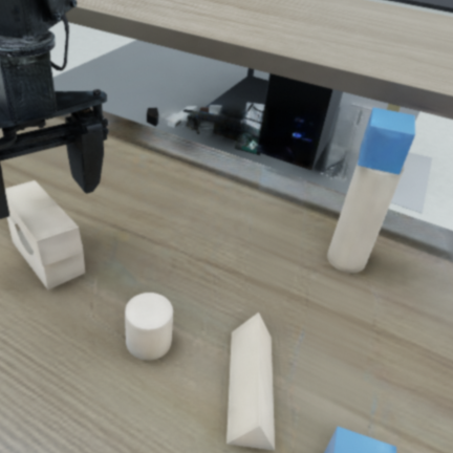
Q1. What width must the gripper clear to close on the short wooden cylinder near (149, 343) (m)?
A1. 0.027 meters

Q2. Exceeds 0.07 meters in width: the blue cube near (390, 131)? (yes/no)
A2. No

Q3. What is the true length of the short wooden cylinder near (149, 343), not its size in pixels (m)?
A3. 0.041 meters

Q4. Camera distance of the blue cube near (390, 131) (m)?
A4. 0.298 meters

Q5. How wide do my fingers need to spread to hold the tall wooden cylinder near (363, 195) (m)?
A5. 0.029 meters

Q6. Between the long wooden block near (49, 243) and the short wooden cylinder near (149, 343), how far is it (m)?
A6. 0.092 meters

Q7. From this vantage point, how far off is the long wooden block near (49, 243) (m)?
A7. 0.313 meters

Q8. How far does the short wooden cylinder near (149, 343) lie from the point of view of this shot (m)?
A8. 0.289 meters

